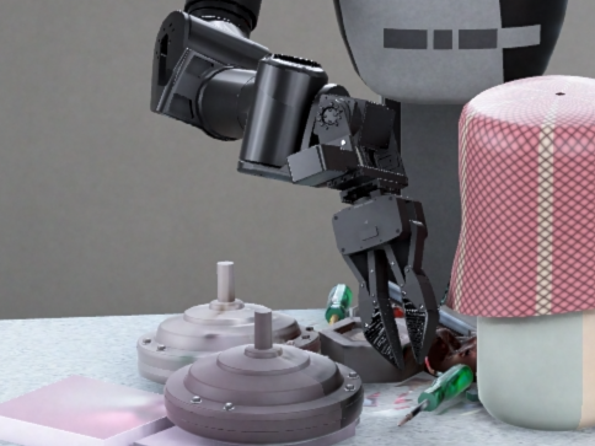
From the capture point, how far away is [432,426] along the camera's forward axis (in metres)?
3.84

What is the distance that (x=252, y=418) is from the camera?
12.061ft

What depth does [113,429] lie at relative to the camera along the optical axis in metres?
3.76

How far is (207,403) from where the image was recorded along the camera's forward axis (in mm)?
3704

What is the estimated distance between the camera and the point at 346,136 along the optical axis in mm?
3864

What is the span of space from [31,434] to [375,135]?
1.577 feet

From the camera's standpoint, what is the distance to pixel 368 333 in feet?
12.73

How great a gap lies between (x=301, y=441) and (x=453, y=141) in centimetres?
100.3

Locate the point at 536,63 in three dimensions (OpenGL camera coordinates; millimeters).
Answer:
(278, 186, -4398)

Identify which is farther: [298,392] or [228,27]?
[228,27]

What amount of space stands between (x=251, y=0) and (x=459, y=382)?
58.7 cm

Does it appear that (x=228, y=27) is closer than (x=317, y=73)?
No

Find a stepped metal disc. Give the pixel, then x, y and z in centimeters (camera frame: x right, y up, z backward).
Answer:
(224, 395), at (-7.1, -16.8, -370.3)

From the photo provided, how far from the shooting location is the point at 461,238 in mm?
3823

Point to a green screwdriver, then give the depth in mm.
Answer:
[451, 382], 3904 mm

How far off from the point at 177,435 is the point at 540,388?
36.6cm

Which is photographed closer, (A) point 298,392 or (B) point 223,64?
(A) point 298,392

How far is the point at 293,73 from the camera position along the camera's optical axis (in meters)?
3.94

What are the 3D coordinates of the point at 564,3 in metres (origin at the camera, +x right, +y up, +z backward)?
(0.312, 0.257, -4.402)
